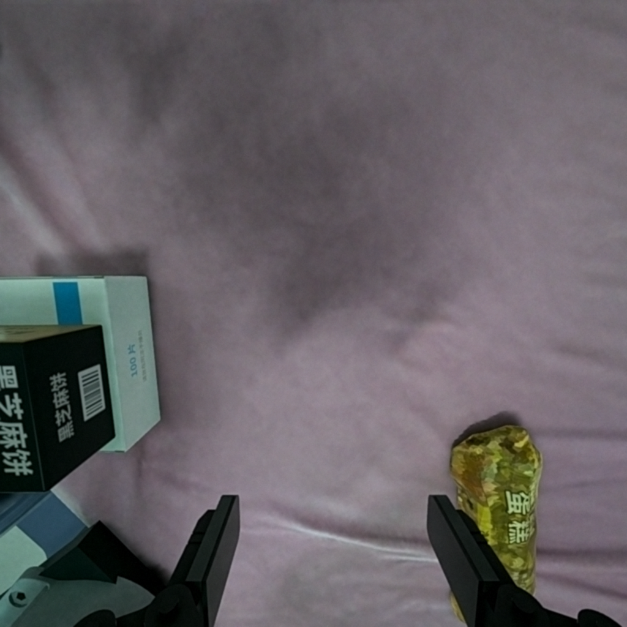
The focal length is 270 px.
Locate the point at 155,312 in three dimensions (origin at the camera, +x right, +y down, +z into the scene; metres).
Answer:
(-0.136, -0.001, 0.235)

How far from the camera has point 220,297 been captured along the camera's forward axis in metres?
0.234

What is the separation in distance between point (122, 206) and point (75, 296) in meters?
0.086

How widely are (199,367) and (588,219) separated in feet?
1.160

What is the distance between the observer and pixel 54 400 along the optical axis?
0.495 feet

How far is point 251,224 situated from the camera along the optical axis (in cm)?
22.7

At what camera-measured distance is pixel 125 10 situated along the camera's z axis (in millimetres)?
207

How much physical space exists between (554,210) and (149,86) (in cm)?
34.0

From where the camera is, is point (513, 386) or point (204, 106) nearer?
point (204, 106)

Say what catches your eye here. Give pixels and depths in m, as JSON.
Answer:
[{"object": "white box", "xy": [131, 389], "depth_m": 0.208}]

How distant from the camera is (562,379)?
9.58 inches

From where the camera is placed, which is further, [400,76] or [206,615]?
[400,76]

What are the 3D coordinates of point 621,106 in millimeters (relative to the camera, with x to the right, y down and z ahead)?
(245, -165, 217)

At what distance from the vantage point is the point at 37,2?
206 mm

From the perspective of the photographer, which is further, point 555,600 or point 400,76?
point 555,600

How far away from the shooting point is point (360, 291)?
234 millimetres

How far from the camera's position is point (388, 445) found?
9.92 inches

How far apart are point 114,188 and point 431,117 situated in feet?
0.859
